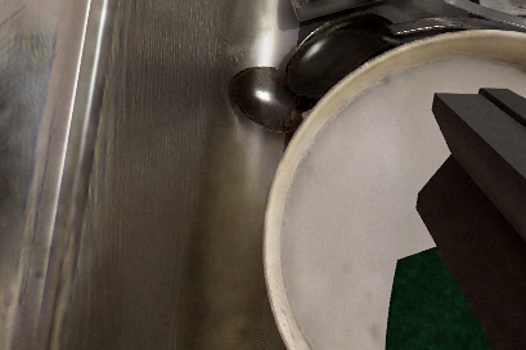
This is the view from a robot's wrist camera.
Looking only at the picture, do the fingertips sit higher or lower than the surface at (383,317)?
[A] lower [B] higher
B
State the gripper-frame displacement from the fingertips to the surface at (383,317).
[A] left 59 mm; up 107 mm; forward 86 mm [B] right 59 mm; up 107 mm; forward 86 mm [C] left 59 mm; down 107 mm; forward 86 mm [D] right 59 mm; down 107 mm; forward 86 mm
D
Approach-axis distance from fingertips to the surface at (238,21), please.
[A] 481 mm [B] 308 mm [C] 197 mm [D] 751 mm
C
